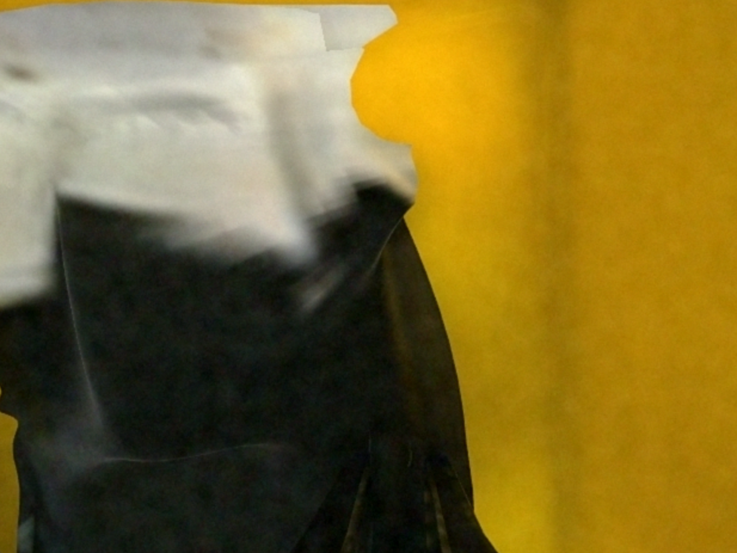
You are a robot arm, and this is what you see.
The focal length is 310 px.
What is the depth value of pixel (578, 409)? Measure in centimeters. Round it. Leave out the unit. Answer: 7
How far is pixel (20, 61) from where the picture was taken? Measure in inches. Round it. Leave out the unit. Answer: 3
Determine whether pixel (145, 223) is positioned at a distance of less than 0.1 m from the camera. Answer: Yep
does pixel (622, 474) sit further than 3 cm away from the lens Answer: Yep
